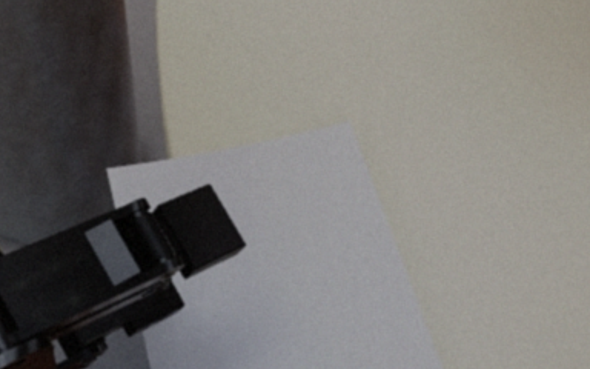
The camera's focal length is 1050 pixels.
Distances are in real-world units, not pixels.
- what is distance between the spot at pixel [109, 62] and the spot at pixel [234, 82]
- 15.6 in.
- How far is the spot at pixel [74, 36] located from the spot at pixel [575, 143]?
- 16.4 in.
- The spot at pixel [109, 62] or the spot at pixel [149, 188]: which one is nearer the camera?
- The spot at pixel [149, 188].
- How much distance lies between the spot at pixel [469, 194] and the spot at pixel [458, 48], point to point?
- 2.6 in.
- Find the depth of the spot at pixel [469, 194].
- 14.6 in.
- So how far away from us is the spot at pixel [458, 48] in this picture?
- 16.0 in.
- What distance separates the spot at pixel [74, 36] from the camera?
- 27.8 in.
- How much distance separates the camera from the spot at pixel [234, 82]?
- 15.4 in.
